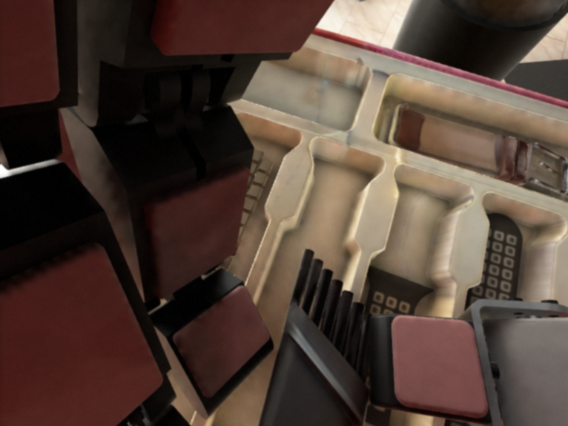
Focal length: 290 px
**Question:** Is the surface at 349,396 more distant from the camera than 10 cm?
**Answer:** Nope

**Question:** Give the 3D distance separating the black brush nozzle seen at 328,366 and the surface at 413,79.
**Answer:** The distance from the black brush nozzle seen at 328,366 to the surface at 413,79 is 15.2 cm.

**Question:** Depth of the surface at 490,25 from the viewer?
**Answer:** The picture puts the surface at 490,25 at a depth of 31.4 cm.

**Question:** Who is nearer to the camera, the black brush nozzle seen at 328,366 or the surface at 454,69?
**Answer:** Of the surface at 454,69 and the black brush nozzle seen at 328,366, the one nearer the lens is the black brush nozzle seen at 328,366.

**Question:** What depth would a depth sensor at the camera report for the surface at 525,174?
**Answer:** The picture puts the surface at 525,174 at a depth of 14.9 cm.

